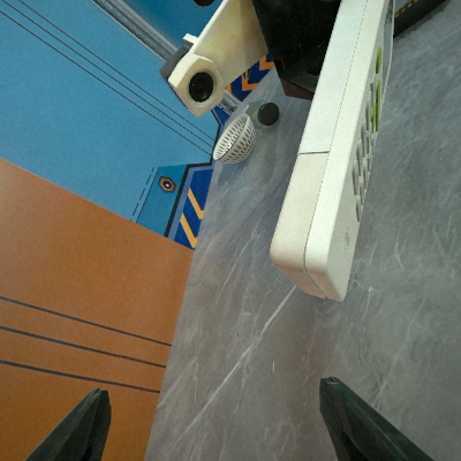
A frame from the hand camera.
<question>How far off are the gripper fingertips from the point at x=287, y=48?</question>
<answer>That's about 21.7 cm.</answer>
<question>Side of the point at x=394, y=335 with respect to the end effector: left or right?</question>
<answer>The answer is right.</answer>
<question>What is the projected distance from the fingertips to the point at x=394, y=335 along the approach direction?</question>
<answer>Something like 7.8 cm.</answer>
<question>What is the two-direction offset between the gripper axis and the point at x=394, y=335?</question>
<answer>It's 13.6 cm to the right and 4.5 cm down in the gripper's frame.</answer>
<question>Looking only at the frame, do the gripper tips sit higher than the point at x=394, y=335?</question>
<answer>No.</answer>
